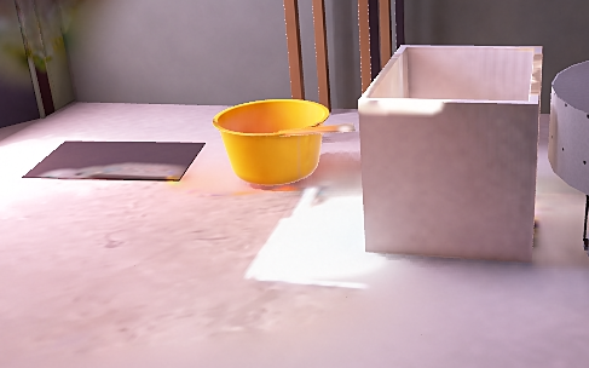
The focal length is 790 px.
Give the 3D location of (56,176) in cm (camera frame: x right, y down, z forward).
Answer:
(-61.5, -2.0, 212.0)

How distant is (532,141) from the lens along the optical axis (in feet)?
4.579

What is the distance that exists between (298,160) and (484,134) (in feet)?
1.952

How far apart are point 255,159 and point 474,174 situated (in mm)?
615

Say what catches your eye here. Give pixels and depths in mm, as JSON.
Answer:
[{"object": "white box", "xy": [446, 197], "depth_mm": 1489}, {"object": "yellow basin", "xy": [290, 143], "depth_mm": 1874}]

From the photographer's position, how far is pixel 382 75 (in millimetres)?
1616

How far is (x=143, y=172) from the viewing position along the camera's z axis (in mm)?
2096

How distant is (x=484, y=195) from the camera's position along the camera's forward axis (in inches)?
57.63

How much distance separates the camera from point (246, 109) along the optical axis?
2.080 meters

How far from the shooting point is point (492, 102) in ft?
4.583

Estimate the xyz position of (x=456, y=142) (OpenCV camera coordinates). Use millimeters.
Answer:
(300, -77, 1440)

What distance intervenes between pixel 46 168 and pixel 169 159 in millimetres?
324

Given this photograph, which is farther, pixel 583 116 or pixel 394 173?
pixel 394 173

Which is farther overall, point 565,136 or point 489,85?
point 489,85

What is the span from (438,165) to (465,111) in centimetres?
11.7

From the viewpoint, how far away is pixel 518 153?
141.3 centimetres

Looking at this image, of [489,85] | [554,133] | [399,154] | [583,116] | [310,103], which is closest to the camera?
[583,116]

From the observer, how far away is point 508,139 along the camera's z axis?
4.621ft
